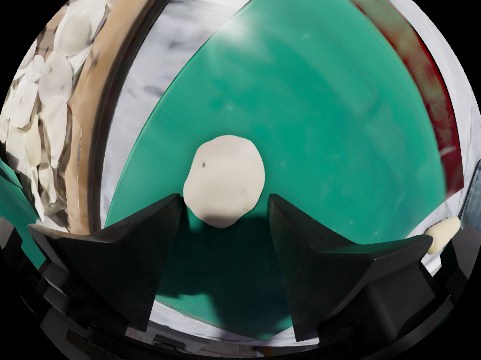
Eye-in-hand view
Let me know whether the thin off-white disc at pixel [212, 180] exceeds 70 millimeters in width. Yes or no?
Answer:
no
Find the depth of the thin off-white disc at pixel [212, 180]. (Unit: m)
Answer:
0.085 meters
